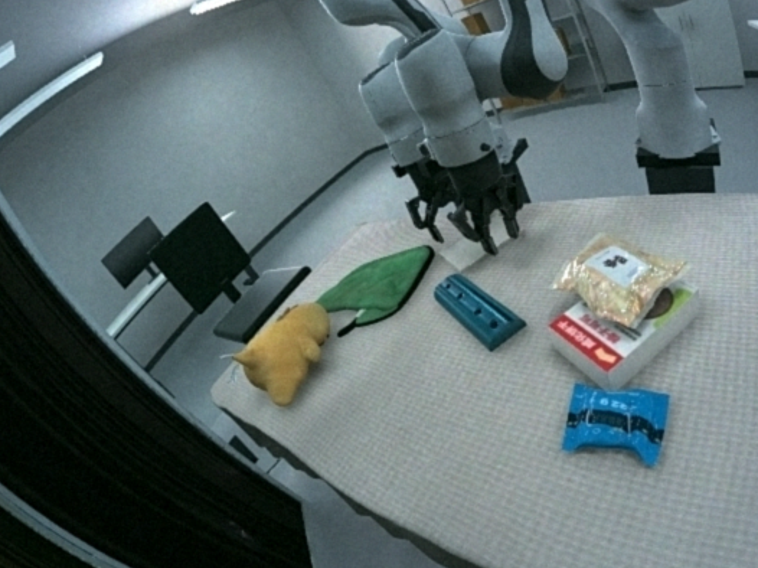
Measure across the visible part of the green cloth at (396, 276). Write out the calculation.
Real span ≈ 19.7 cm
Opposite edges: (347, 309), (435, 251)
Apparent span = sqrt((435 - 347)^2 + (309 - 251)^2) = 105 px
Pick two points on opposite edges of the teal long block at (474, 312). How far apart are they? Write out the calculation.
Real span ≈ 5.8 cm
Opposite edges: (462, 326), (491, 295)
Apparent span = sqrt((491 - 462)^2 + (326 - 295)^2) = 42 px
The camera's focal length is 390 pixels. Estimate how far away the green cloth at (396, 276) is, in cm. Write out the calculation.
Distance = focal length * real span / apparent span = 390 * 19.7 / 105 = 73.2 cm
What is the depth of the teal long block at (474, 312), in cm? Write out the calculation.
Distance = focal length * real span / apparent span = 390 * 5.8 / 42 = 53.9 cm
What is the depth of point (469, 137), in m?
0.45
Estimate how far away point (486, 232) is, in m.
0.57
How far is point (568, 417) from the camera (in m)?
0.36
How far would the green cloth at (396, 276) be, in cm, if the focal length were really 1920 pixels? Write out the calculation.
Distance = focal length * real span / apparent span = 1920 * 19.7 / 105 = 360.2 cm
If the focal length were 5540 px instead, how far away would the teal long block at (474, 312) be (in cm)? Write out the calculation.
Distance = focal length * real span / apparent span = 5540 * 5.8 / 42 = 765.0 cm
